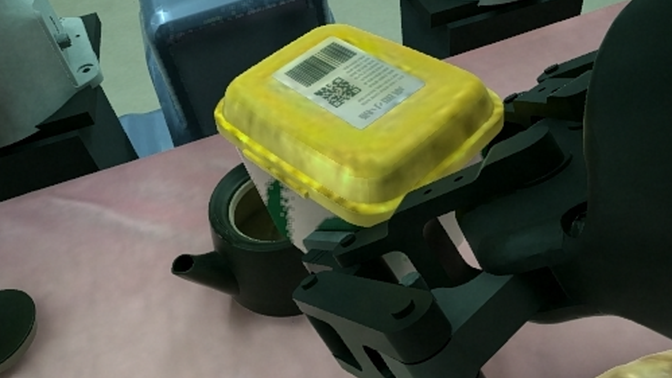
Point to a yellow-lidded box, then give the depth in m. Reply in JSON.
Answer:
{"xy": [317, 96], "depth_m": 0.183}

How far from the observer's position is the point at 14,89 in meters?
0.47

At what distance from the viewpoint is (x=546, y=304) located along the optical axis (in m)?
0.11

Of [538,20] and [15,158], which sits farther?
[538,20]

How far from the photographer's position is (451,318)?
108 mm

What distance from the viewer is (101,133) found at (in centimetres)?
56.6

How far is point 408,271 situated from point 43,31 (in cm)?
43.2

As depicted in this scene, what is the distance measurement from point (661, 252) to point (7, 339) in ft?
1.19

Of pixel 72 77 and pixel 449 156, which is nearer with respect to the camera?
pixel 449 156

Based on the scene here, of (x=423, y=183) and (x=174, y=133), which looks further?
(x=174, y=133)

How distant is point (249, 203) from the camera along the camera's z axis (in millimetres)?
381

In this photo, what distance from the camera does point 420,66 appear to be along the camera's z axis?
0.616ft

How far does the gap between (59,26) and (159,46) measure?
112 mm

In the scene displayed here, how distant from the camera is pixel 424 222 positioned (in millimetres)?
140

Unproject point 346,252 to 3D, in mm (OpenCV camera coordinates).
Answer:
(3, 18, 154)

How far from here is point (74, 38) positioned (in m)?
0.59

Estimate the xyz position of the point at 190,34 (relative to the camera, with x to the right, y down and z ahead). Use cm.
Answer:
(-15.6, -16.6, 58.2)

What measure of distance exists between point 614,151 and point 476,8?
0.48 meters
